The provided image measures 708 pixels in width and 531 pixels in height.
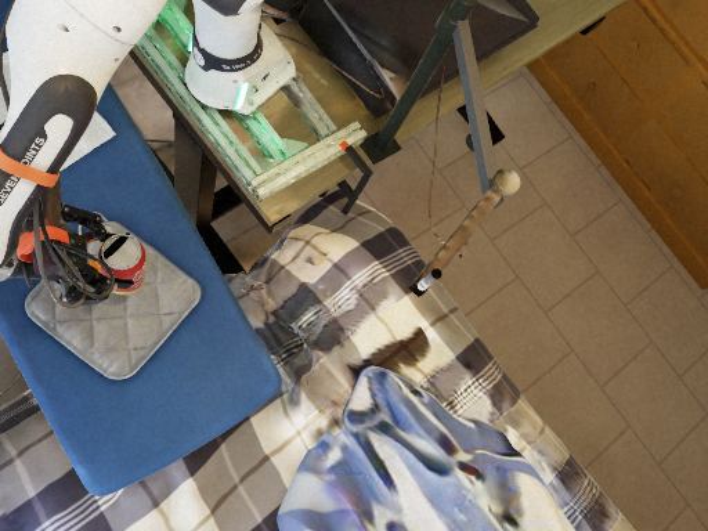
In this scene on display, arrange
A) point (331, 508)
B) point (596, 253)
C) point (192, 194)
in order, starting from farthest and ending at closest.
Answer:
point (596, 253), point (192, 194), point (331, 508)

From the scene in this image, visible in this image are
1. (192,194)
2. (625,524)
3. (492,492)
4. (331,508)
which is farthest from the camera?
(192,194)

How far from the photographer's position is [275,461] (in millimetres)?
1242

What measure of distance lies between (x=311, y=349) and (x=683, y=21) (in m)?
1.640

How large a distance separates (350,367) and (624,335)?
1.455 m

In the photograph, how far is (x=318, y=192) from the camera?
4.424ft

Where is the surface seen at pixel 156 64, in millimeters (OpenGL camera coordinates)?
(-394, 402, -1310)

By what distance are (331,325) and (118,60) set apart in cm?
76.1

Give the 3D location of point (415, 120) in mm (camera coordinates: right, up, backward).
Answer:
(137, 322, -1460)

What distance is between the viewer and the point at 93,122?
3.819 feet

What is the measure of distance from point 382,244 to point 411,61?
0.395 metres

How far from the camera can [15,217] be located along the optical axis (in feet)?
2.186

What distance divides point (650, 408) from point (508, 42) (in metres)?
1.501

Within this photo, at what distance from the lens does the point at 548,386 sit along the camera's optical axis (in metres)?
2.234

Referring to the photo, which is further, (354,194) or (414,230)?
(414,230)

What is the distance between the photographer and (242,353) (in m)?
1.114

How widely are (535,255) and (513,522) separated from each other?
128.3 centimetres

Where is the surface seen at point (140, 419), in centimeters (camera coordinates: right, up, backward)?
(-33.6, -24.2, -103.1)

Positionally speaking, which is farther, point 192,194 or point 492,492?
point 192,194

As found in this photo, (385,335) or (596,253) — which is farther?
(596,253)

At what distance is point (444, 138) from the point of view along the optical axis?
2448mm

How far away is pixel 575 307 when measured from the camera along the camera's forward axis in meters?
2.361

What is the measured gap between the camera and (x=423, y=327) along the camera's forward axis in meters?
1.382
